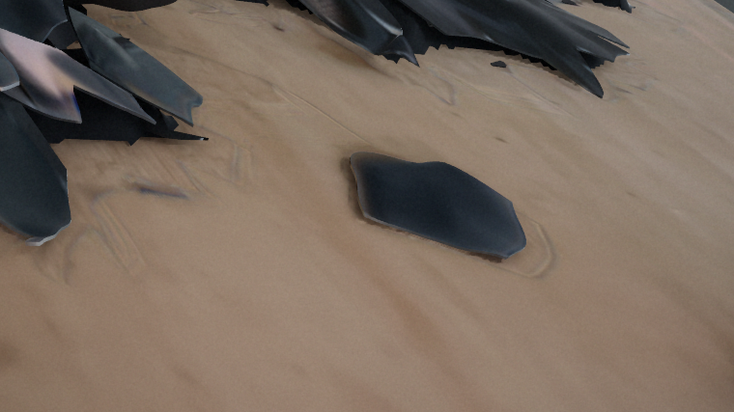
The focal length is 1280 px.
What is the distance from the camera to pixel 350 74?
69.5 centimetres

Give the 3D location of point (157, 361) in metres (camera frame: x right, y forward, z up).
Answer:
(-0.068, 0.418, -0.051)

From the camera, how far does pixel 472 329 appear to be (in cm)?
50.7

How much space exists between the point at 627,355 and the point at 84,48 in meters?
0.261

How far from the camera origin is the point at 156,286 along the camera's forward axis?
1.493 ft

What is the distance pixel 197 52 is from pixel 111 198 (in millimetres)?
170

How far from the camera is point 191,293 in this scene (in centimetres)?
45.9

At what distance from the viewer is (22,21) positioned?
0.540 meters

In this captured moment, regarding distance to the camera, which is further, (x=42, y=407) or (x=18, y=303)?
(x=18, y=303)

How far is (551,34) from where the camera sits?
843 millimetres

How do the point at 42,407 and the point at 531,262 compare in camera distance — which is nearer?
the point at 42,407

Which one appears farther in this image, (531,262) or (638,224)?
(638,224)

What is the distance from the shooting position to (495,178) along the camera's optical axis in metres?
0.644

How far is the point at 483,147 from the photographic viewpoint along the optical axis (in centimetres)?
67.3

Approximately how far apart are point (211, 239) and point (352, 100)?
189 millimetres

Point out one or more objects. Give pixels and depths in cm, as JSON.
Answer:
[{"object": "dark slate-blue scrap", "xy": [467, 224], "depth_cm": 57.5}]

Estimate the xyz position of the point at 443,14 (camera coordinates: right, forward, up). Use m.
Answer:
(0.047, 0.792, 0.118)

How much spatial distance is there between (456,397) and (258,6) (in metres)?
0.344
